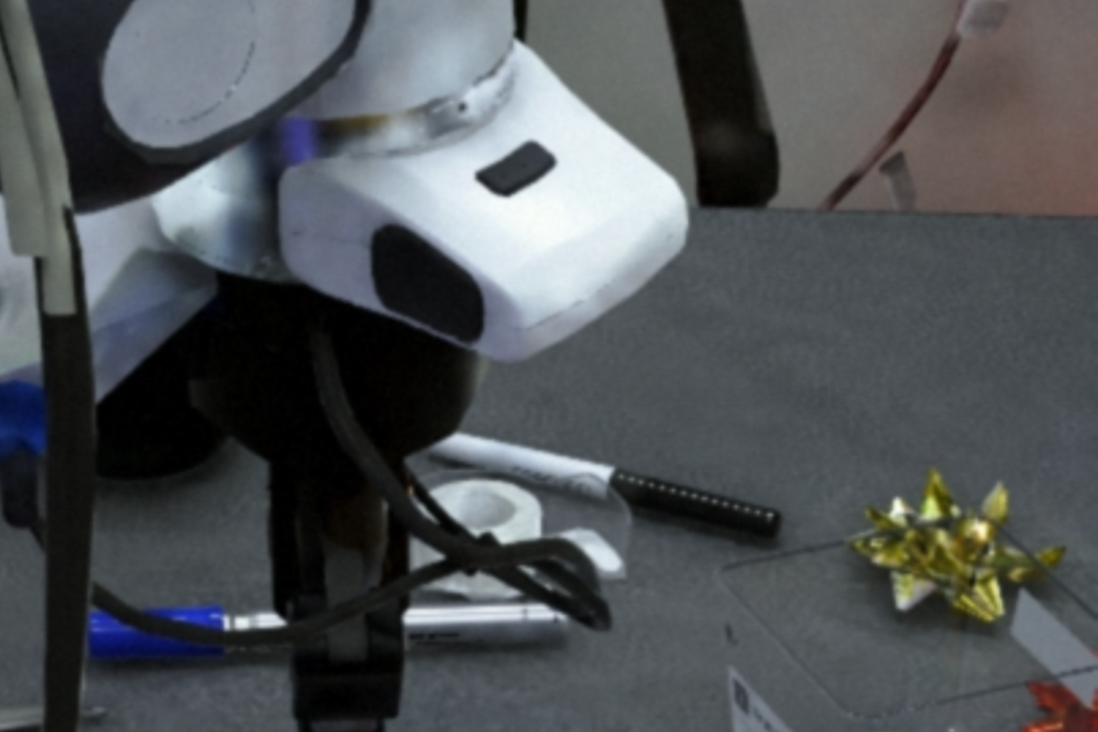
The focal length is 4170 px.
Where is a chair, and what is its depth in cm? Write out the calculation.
Pixel: (738, 113)
Opposite edges: (677, 76), (756, 61)
Size in the image = √((756 - 677)² + (76 - 61)²) = 80 px
Real size ≈ 4.3 cm
Depth = focal length × real size / size in the image = 4170 × 4.3 / 80 = 224.1 cm
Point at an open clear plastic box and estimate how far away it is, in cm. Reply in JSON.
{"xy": [921, 662], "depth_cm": 133.5}
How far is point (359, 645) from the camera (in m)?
1.016
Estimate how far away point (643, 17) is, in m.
2.932
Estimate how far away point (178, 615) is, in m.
1.385
